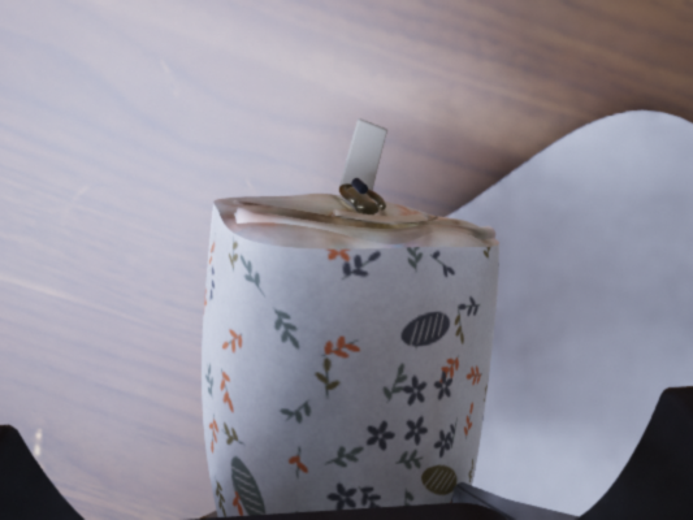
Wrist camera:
So is the white patterned pen bag near (369, 316) further from the camera than 7 cm, would you say? True or false? -> True
What's the distance from my viewpoint to the surface at (342, 185)? Give it in centimetres. Just the number. -> 12.9
From the camera's point of view, which is nearer: the surface at (78, 121) or the surface at (339, 259)? -> surface at (339, 259)
distance camera the surface at (598, 221)
Give it in centimetres. Just the number. -> 21.3
What's the z-distance of the surface at (263, 60) from the camera? Give it in centimetres. Just the number. -> 20.3
Order the surface at (468, 375) and the surface at (126, 312) by distance to the camera: which is closest? -> surface at (468, 375)
What's the straight distance from the white patterned pen bag near (369, 316) over to the surface at (342, 185)? Give it in centimetres. Just the number. -> 3.2
